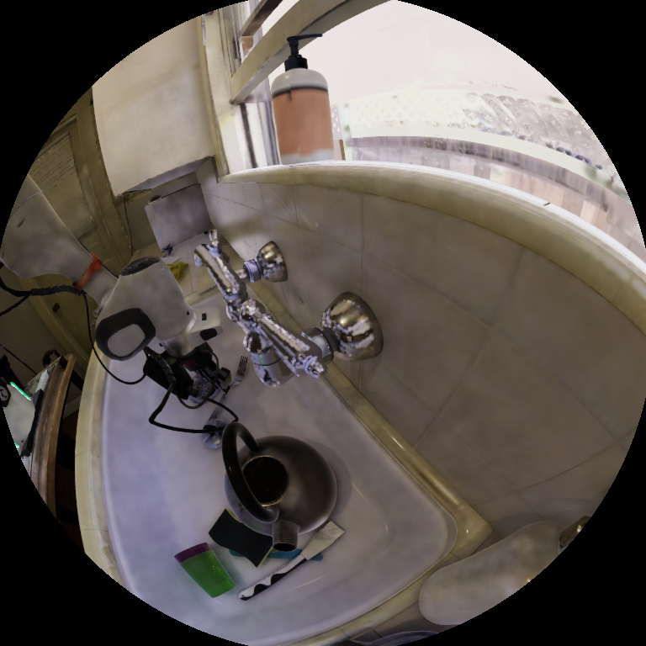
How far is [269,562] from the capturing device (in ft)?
0.77

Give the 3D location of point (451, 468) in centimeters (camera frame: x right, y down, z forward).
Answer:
(13.6, 15.4, 18.0)

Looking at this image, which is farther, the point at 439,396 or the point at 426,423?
the point at 426,423

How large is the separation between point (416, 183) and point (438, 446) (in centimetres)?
22.8

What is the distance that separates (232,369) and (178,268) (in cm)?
38.5

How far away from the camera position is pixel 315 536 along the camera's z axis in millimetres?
265

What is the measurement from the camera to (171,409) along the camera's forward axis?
498mm

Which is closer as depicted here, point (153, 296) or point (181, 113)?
point (153, 296)

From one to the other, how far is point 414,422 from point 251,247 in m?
0.49

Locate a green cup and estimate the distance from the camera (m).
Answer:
(207, 554), 0.206 m

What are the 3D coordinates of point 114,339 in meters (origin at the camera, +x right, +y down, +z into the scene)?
(-0.309, 0.024, 0.238)

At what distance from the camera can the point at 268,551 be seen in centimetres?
24.2

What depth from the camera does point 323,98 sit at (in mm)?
162

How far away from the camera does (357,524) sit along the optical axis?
28.4 centimetres

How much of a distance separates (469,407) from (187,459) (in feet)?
1.81

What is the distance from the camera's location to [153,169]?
41.1 centimetres

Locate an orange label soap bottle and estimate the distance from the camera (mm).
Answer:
(305, 142), 190 mm

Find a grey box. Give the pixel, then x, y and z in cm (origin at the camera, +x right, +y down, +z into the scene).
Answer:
(191, 211), at (-62.7, -53.1, 87.2)

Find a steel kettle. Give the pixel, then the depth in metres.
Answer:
[272,481], 0.356 metres

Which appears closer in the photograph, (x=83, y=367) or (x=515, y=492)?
(x=515, y=492)

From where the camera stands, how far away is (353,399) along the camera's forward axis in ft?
1.01
